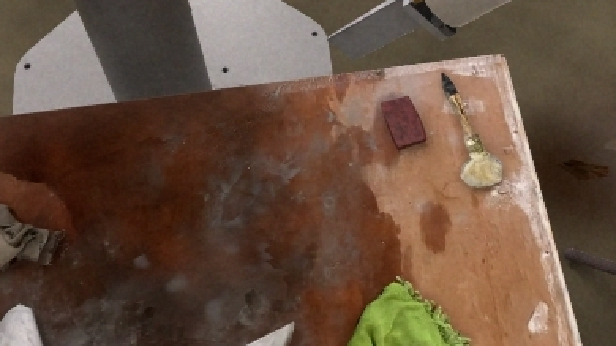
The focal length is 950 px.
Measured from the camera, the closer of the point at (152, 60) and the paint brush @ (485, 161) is the paint brush @ (485, 161).
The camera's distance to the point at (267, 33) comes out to 6 ft.
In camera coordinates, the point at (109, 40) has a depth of 5 ft.
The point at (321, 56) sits 6 ft from the camera.
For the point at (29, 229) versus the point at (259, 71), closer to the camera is the point at (29, 229).
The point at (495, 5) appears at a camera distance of 2 ft.
